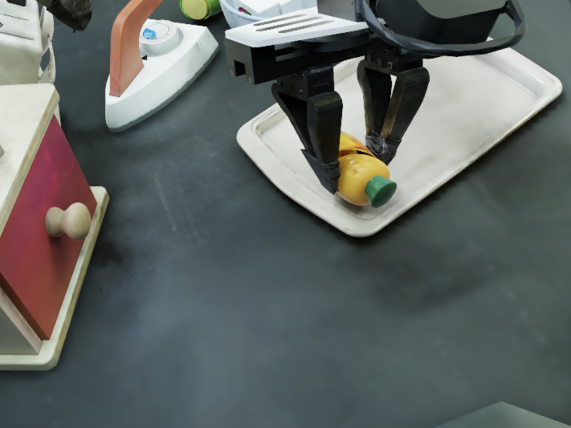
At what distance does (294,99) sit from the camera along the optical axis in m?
0.445

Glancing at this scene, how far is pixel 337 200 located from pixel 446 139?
0.097 m

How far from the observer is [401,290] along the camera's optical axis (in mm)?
440

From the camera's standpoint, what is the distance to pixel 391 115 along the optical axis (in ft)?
1.485

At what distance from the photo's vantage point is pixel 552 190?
0.477 m

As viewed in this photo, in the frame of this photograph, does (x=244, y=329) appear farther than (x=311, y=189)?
No

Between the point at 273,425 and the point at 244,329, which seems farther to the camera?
the point at 244,329

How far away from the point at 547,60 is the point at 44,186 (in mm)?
399

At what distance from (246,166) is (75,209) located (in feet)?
0.478

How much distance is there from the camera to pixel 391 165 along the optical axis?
1.666 feet

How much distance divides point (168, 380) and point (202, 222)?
0.402 ft

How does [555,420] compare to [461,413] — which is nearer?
[555,420]

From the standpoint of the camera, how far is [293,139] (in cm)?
53.9

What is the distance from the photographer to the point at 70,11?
32.7 centimetres

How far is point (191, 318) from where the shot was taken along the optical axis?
447 millimetres

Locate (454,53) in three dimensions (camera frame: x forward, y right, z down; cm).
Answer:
(31.2, 7.5, -7.2)

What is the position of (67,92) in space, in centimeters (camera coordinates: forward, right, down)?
(61.9, -19.4, -10.8)
